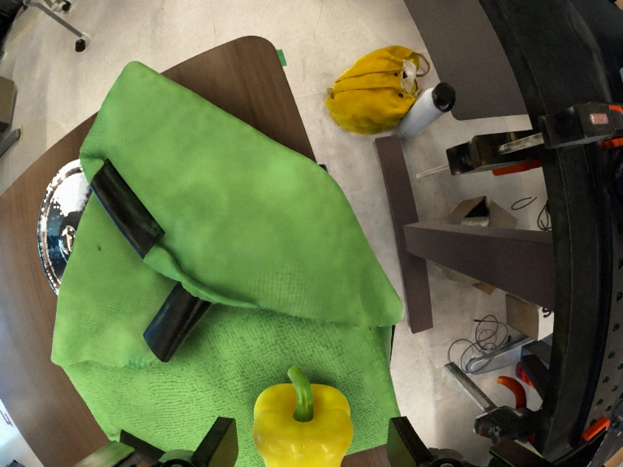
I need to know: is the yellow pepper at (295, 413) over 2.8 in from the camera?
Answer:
Yes.
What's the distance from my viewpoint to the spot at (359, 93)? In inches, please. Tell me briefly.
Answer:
27.5 in from the camera.
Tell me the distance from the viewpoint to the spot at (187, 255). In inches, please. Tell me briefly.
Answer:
The spot at (187, 255) sits about 4.5 in away.
